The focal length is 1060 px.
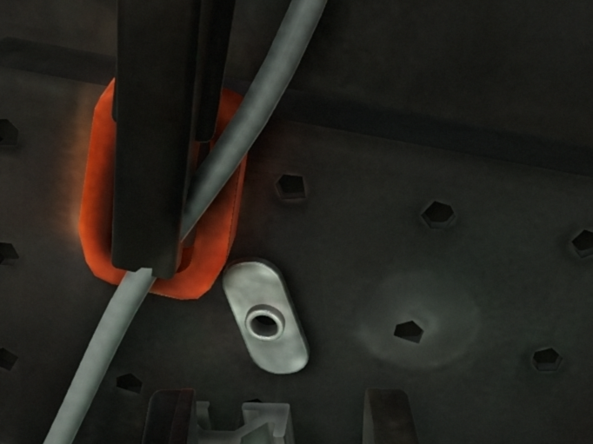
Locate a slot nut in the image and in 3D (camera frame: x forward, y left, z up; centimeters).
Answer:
(260, 293), at (18.9, 0.6, -1.3)

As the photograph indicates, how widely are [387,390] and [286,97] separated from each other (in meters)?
0.05

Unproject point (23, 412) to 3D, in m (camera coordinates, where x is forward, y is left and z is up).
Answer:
(0.215, 0.056, -0.039)

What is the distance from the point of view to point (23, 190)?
18.8 cm

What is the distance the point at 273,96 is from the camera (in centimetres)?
15.7

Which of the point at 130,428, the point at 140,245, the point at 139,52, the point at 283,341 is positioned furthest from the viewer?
the point at 130,428

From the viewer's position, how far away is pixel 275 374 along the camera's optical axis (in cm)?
20.1

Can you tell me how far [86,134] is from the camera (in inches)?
7.09

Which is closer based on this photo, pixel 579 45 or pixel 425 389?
pixel 579 45

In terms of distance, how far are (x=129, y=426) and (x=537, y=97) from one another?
0.10m

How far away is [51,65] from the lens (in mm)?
179

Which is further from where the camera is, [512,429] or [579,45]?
[512,429]

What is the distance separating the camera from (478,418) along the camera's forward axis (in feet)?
0.66

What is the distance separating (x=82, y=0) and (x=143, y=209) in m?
0.04

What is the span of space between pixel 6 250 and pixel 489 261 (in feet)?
0.29

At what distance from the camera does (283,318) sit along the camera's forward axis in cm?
19.0

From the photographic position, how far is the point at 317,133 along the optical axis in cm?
17.4

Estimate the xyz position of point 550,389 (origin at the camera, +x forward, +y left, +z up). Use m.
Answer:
(0.195, -0.047, -0.031)
